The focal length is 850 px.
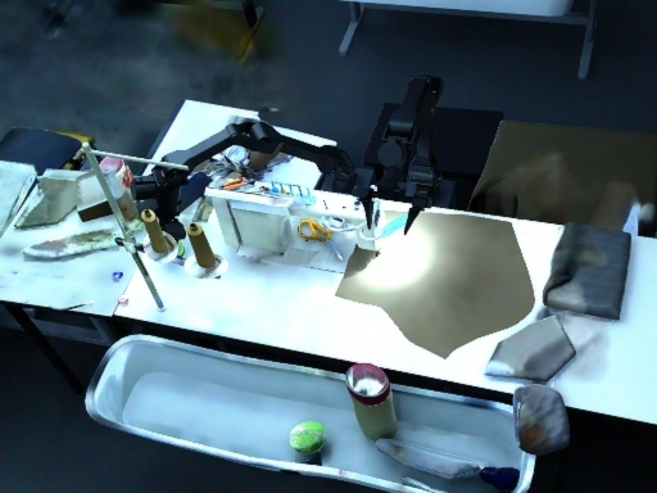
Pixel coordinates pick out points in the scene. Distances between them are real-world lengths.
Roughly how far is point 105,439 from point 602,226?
1.81 metres

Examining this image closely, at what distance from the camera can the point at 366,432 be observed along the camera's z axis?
2.19 meters

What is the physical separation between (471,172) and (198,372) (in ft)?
3.77

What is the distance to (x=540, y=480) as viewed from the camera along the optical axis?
8.728 ft

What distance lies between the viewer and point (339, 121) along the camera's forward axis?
3738 mm

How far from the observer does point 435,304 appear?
2257mm

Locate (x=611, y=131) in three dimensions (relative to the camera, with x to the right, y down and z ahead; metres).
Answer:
(0.921, -0.374, 2.762)

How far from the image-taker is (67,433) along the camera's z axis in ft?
9.83

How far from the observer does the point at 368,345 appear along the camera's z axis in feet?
7.26

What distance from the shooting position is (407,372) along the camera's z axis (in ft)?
7.06

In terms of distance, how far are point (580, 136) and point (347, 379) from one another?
1.29 metres

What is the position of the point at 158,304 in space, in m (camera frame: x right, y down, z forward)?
(-0.470, 0.161, 2.347)

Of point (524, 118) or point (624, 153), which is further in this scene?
point (524, 118)

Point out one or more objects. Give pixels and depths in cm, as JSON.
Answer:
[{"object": "thread stand", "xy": [152, 254], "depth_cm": 207.2}, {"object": "white boxy structure", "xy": [245, 224], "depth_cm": 238.5}]

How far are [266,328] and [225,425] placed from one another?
30.0cm

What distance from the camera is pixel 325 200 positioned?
7.385 feet

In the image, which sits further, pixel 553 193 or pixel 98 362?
pixel 98 362

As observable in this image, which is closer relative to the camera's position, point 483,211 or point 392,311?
point 392,311
